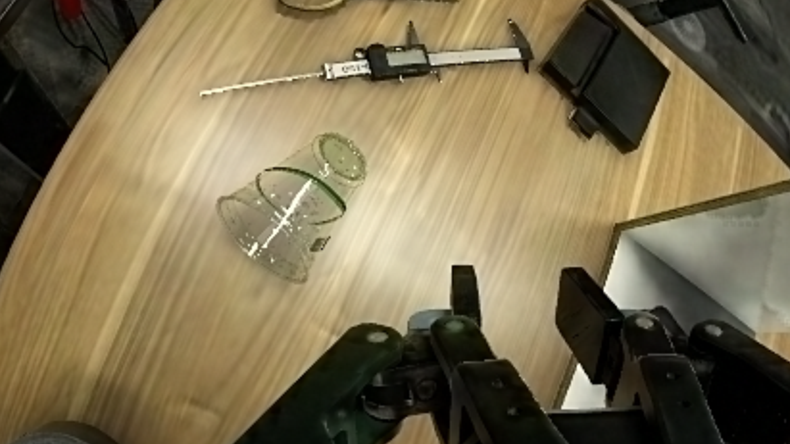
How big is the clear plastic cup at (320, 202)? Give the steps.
Actual size ≈ 12.1 cm
Opposite edges: (243, 251), (366, 174)
Apparent size = √((366 - 243)² + (251 - 174)²) = 145 px
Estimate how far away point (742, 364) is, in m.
0.108
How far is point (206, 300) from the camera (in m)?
0.405
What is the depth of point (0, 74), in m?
0.406
